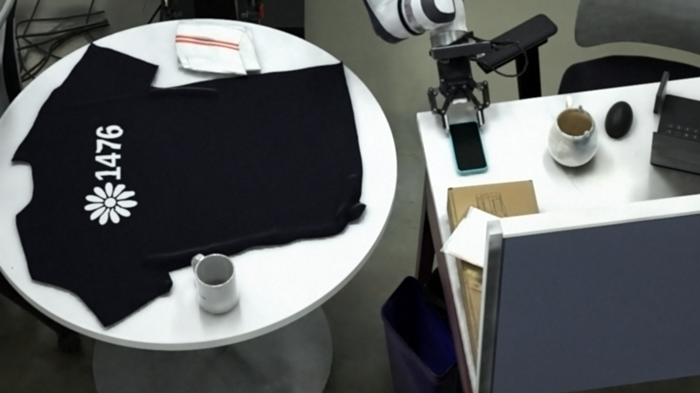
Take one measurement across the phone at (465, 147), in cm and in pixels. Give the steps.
Actual size: about 7.0 cm
Endpoints: (452, 150), (482, 144)
Apparent size = sqrt((482 - 452)^2 + (150 - 144)^2) = 31 px
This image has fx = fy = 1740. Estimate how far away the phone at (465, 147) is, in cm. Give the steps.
Depth = focal length * actual size / apparent size = 1740 * 7.0 / 31 = 392.9 cm
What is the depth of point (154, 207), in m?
3.739
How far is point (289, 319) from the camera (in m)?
3.570
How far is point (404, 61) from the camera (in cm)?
503.9
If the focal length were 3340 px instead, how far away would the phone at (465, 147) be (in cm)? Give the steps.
Depth = focal length * actual size / apparent size = 3340 * 7.0 / 31 = 754.2 cm
